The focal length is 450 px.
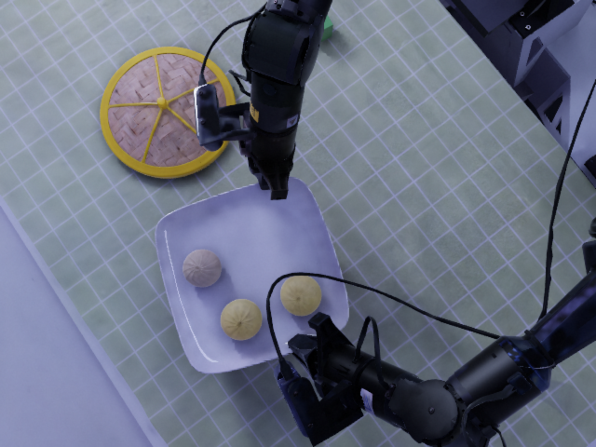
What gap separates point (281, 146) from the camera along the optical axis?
1.703 ft

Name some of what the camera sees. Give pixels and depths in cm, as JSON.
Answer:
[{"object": "yellow steamed bun", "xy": [299, 303], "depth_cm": 58.1}]

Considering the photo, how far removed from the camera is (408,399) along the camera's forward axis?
428mm

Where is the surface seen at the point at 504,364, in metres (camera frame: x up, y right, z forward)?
(-0.125, 0.182, 0.394)

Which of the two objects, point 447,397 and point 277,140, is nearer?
point 447,397

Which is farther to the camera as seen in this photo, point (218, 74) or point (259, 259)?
point (218, 74)

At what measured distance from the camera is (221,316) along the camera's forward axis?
59.1 centimetres

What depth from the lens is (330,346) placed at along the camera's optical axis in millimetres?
523

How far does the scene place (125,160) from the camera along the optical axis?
0.711 m

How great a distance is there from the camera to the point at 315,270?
2.043 feet

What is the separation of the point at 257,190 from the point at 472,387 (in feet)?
1.220

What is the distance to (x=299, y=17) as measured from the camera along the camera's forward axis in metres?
0.406

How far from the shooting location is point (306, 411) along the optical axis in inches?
18.04

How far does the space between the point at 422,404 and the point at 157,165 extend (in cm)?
51.9

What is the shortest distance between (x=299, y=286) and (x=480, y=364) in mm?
245

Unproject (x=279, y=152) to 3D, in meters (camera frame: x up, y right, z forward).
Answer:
(0.084, -0.021, 0.527)

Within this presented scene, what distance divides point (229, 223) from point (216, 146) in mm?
145

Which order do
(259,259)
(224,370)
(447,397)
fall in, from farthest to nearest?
1. (259,259)
2. (224,370)
3. (447,397)
